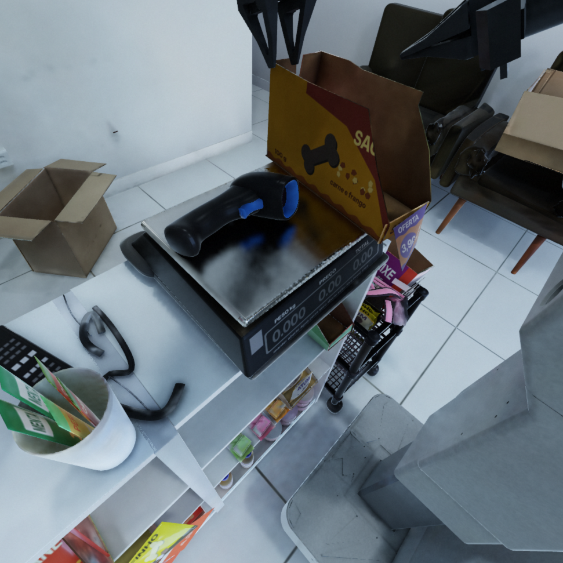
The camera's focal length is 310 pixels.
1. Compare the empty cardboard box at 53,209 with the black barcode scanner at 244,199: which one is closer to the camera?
the black barcode scanner
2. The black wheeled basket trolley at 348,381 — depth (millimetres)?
1056mm
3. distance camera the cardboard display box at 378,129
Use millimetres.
481mm
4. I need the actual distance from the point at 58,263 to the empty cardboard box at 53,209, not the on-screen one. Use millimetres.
346mm
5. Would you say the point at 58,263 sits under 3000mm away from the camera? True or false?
true
